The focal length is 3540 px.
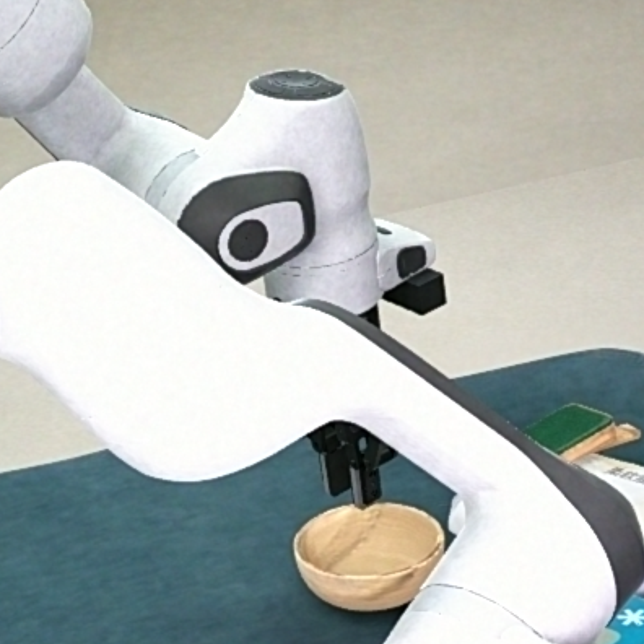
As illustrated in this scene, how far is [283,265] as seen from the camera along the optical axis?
2.577 meters

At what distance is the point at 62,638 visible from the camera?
2.726m

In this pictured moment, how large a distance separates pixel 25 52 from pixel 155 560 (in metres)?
0.605

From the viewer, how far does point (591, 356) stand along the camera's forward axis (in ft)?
10.112

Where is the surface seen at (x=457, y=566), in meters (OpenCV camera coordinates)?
(0.074, 0.133, 1.924)

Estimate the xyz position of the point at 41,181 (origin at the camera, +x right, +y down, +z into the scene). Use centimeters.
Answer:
(-14.4, -7.2, 181.7)

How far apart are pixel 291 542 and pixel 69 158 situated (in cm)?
43.4

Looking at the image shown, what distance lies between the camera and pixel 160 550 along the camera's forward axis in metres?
2.836

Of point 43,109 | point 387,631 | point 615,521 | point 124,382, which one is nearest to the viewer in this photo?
point 124,382

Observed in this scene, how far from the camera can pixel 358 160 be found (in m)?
2.553

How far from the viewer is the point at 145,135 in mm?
2567

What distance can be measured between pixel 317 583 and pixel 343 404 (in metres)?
0.848

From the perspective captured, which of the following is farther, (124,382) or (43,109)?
(43,109)

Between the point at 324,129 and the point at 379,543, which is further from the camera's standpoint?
the point at 379,543

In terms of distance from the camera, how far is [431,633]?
74.62 inches

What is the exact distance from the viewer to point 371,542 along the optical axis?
2.796m

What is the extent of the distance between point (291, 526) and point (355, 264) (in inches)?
13.82
